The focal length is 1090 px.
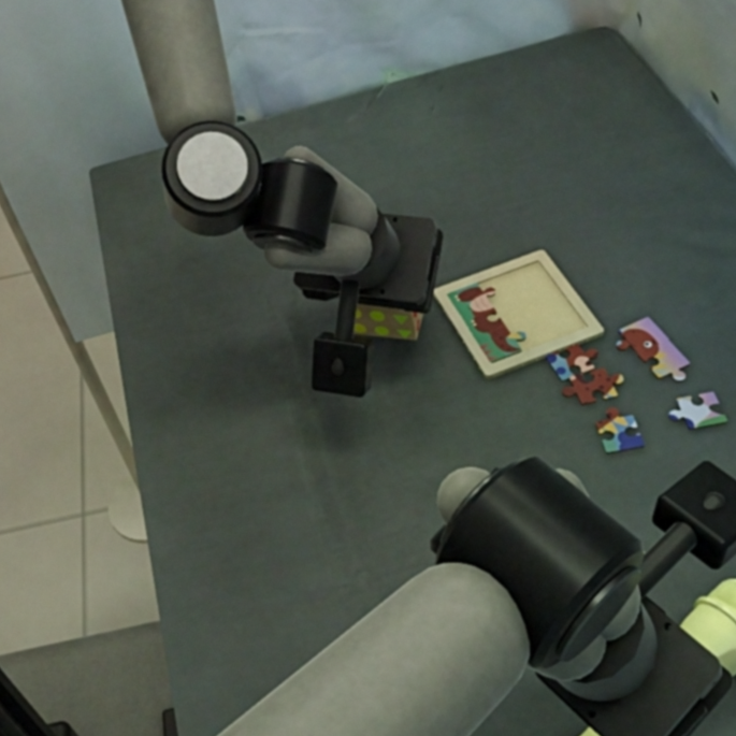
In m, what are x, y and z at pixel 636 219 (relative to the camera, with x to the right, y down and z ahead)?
(0.247, -0.137, 1.012)

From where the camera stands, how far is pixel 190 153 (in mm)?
678

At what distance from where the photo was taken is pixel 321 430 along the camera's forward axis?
90.1 cm

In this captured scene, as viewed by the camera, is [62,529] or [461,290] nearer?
[461,290]

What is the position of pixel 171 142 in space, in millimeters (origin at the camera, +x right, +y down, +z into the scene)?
(-125, -143, 683)

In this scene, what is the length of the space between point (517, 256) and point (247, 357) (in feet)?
0.860

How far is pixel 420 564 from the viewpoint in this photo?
2.672 ft

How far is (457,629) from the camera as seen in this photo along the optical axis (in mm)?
394

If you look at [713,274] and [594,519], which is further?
[713,274]

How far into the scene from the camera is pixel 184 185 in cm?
67.5

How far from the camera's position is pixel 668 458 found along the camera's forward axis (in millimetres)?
848

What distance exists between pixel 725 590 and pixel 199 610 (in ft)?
1.202

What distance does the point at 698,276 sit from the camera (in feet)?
3.150

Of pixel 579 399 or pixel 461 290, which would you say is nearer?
pixel 579 399

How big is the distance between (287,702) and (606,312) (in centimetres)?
63.2

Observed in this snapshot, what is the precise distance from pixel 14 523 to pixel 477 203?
1.076 meters

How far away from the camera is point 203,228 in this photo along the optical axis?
0.710 m
